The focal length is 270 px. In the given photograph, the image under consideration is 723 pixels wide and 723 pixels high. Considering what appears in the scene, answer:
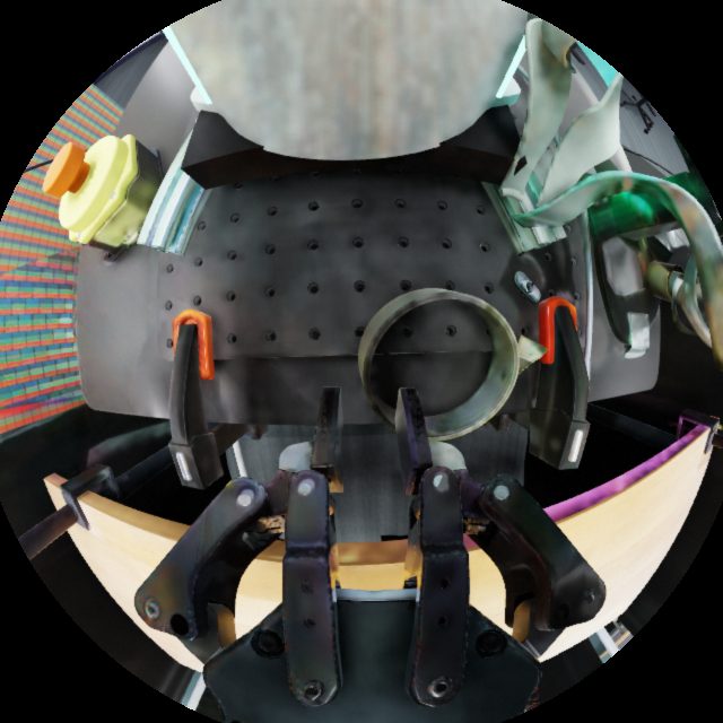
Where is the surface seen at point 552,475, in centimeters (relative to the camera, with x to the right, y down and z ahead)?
(77.0, 45.7, 81.3)

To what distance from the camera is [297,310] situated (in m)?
0.14

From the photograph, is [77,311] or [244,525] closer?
[244,525]

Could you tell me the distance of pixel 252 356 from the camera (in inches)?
5.76

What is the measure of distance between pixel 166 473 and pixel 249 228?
74.6 cm

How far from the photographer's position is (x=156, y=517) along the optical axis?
0.19 metres

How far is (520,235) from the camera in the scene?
13.1 cm

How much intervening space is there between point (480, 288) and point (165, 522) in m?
0.34

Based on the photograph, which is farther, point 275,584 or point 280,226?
point 275,584

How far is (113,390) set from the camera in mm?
162

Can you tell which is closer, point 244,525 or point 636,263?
point 244,525

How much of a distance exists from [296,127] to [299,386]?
13.8 cm

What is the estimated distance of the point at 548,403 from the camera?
0.14 meters

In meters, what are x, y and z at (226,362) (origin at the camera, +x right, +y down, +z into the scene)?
(-0.088, 0.000, 0.159)

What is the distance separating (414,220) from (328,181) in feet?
0.19

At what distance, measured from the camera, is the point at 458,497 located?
6.5 centimetres

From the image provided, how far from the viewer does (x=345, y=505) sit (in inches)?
42.60

